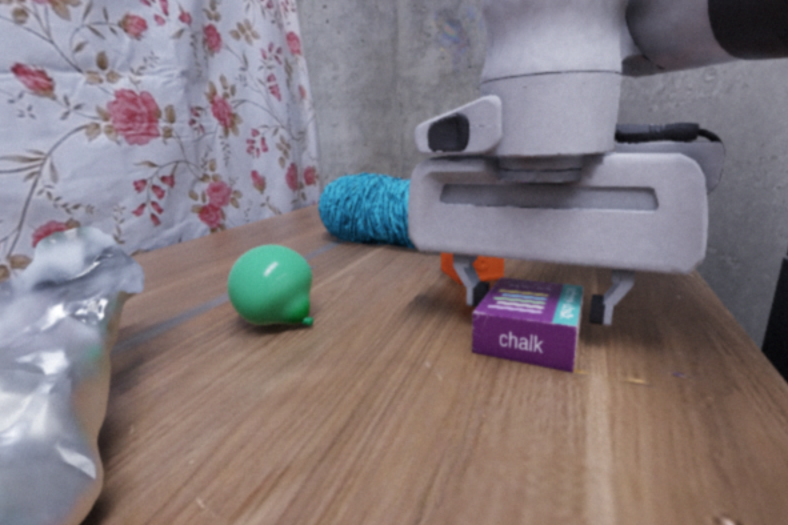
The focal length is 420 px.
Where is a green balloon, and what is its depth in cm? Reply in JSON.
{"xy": [267, 280], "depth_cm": 32.8}
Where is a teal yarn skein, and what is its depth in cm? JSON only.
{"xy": [364, 203], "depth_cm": 59.1}
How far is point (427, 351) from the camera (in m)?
0.315
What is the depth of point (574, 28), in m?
0.232
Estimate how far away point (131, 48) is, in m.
0.616
